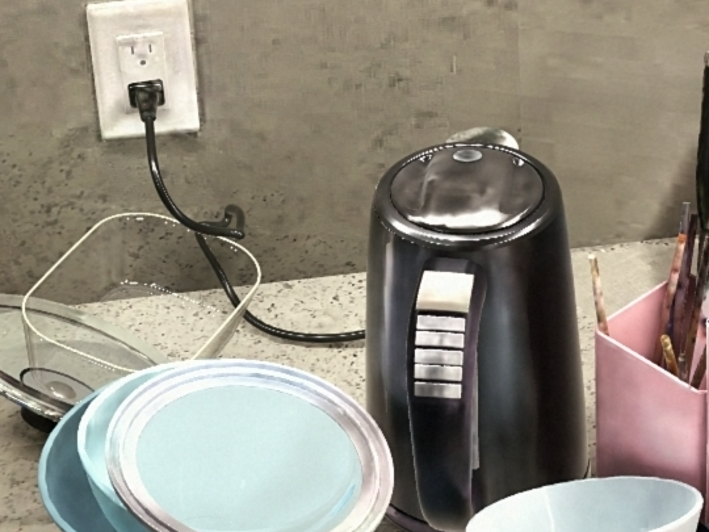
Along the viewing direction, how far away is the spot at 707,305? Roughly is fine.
2.1 m.
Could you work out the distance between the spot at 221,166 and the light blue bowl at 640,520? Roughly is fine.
I get 0.5 m.
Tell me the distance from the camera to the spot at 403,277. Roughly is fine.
That's 2.1 m.
